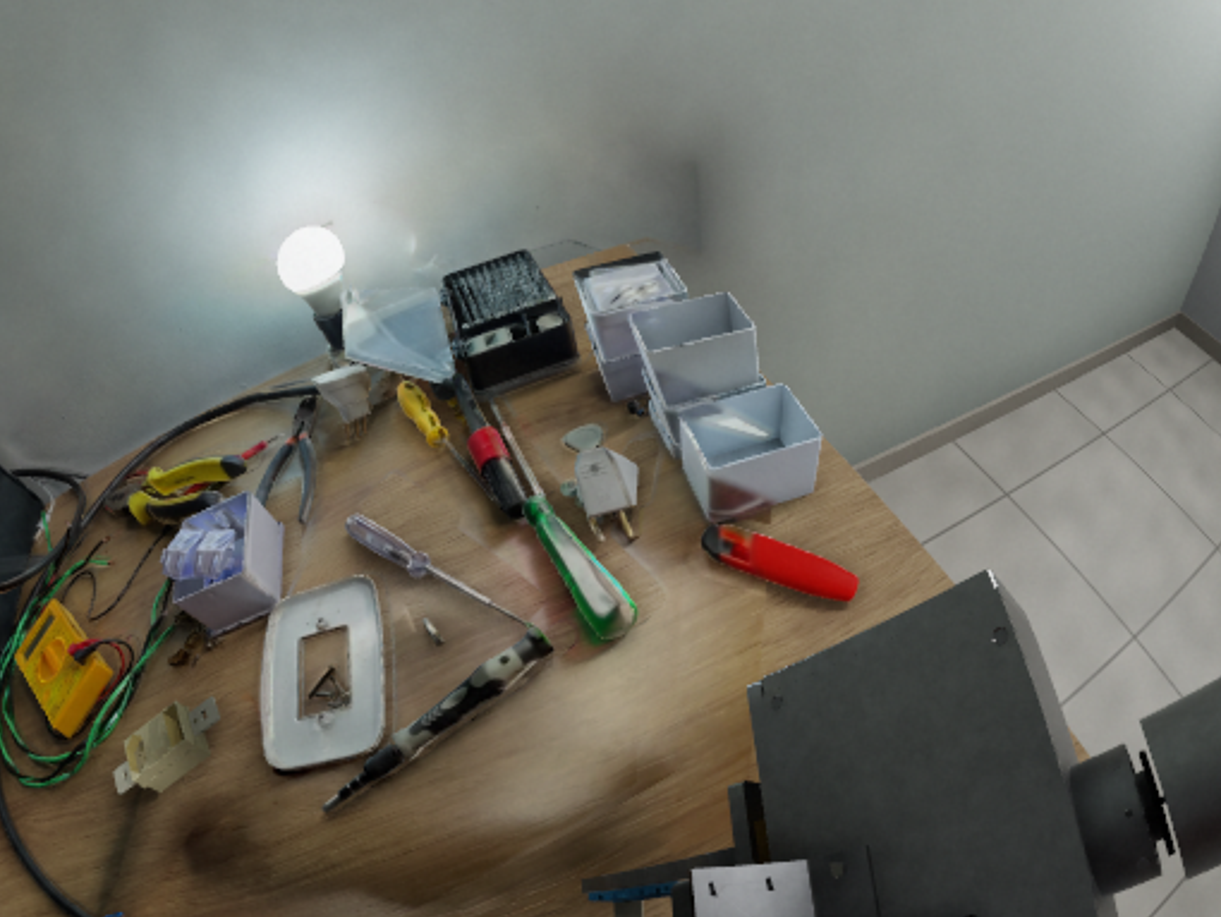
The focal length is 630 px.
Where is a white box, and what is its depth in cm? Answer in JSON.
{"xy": [676, 362], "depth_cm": 37.3}
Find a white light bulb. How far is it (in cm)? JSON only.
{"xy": [317, 276], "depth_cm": 45.8}
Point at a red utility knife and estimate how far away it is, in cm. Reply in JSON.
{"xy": [810, 566], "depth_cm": 36.4}
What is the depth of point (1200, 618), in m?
1.04
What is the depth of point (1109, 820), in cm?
10.2
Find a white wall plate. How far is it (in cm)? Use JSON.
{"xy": [317, 745], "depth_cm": 32.1}
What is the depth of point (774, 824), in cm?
16.0
